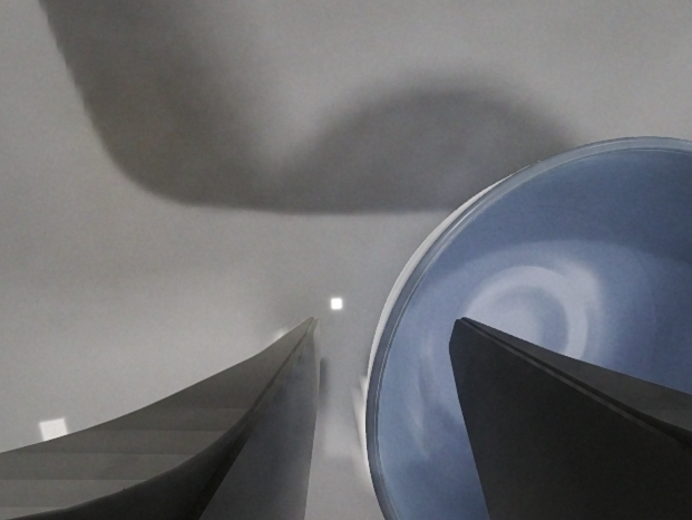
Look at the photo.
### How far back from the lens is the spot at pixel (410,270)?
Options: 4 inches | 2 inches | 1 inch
4 inches

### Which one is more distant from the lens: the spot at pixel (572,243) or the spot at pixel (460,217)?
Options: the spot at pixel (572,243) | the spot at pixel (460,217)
the spot at pixel (572,243)

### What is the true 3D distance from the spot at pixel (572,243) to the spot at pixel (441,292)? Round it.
2 inches

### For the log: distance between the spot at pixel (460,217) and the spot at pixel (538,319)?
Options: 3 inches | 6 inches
3 inches

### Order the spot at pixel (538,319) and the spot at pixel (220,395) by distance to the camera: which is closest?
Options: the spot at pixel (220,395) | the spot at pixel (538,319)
the spot at pixel (220,395)

